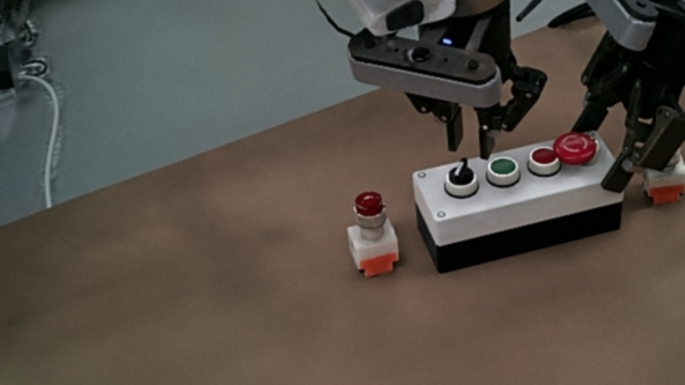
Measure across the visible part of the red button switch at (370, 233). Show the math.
True size ≈ 4.2 cm
Edges: (348, 240), (393, 227)
Size in the image = √((393 − 348)² + (240 − 227)²) = 47 px
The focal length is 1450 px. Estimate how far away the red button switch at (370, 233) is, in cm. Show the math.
Depth = focal length × true size / size in the image = 1450 × 4.2 / 47 = 129.6 cm
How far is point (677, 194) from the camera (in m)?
1.350
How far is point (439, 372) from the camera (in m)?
1.205
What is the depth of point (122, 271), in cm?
131.2
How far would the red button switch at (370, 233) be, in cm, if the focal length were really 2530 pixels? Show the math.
Depth = focal length × true size / size in the image = 2530 × 4.2 / 47 = 226.1 cm
